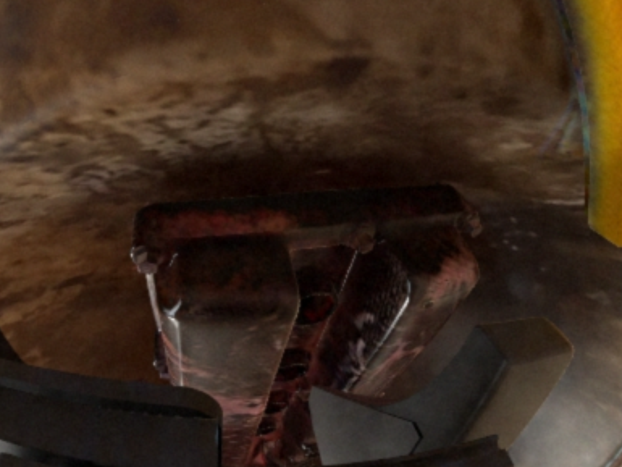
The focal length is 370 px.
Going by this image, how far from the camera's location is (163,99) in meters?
0.097

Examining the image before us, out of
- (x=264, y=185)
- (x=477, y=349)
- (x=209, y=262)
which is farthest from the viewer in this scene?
(x=264, y=185)

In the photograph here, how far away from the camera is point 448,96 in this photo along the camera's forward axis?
0.112 meters

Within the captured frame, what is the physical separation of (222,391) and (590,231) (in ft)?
0.792

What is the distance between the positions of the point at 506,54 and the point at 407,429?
9.9 centimetres

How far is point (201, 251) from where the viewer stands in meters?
0.149

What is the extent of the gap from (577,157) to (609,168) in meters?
0.055

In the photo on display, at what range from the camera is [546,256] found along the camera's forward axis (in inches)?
9.72

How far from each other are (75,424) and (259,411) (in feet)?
0.677

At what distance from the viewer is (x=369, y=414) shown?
9.3 cm

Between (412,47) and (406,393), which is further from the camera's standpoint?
(406,393)

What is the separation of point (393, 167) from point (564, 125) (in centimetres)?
11.8

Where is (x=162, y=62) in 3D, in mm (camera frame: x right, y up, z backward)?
(-36, 43, -79)

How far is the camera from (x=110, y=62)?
76 millimetres

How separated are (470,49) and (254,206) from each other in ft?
0.373

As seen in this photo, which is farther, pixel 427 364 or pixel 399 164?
pixel 427 364

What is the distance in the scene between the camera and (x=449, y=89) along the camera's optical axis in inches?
4.19

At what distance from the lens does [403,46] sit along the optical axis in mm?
85

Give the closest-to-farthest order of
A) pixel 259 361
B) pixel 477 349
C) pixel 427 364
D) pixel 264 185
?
pixel 477 349
pixel 259 361
pixel 264 185
pixel 427 364

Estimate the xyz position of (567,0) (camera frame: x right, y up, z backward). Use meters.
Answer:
(0.076, 0.061, -0.070)

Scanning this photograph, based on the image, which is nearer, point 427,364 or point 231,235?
point 231,235

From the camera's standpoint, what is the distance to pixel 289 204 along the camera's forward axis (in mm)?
169

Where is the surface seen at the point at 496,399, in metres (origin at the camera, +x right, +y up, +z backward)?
(0.033, -0.028, -0.053)
